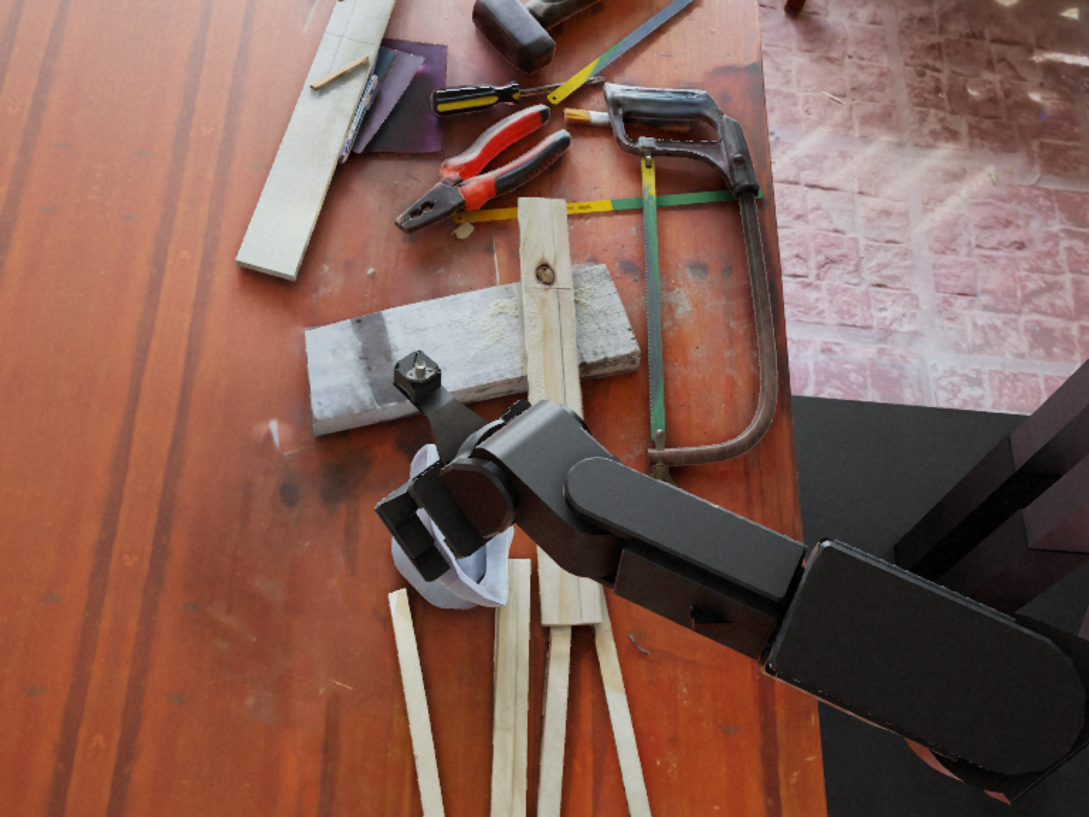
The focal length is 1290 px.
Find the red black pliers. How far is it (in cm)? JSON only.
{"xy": [460, 196], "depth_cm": 122.0}
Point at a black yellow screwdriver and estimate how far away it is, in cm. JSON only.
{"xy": [485, 99], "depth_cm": 128.0}
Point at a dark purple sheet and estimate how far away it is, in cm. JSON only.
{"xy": [423, 129], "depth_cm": 127.5}
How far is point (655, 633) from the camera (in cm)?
106.6
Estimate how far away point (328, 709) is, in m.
1.002
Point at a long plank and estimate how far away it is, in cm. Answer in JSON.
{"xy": [315, 141], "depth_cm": 123.6}
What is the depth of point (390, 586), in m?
1.055
